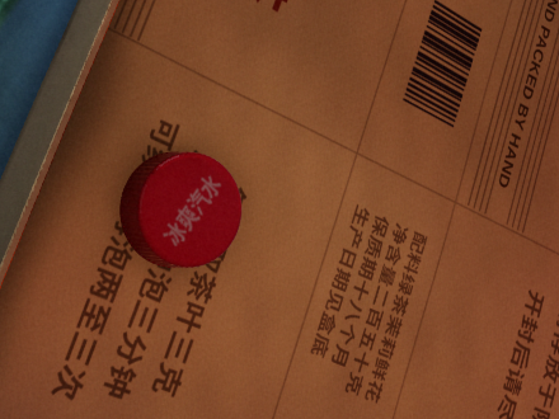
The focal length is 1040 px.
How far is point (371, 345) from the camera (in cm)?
30.7
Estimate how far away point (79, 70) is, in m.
0.242
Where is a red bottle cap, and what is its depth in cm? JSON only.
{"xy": [178, 187], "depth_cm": 26.8}
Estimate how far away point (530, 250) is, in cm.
34.1
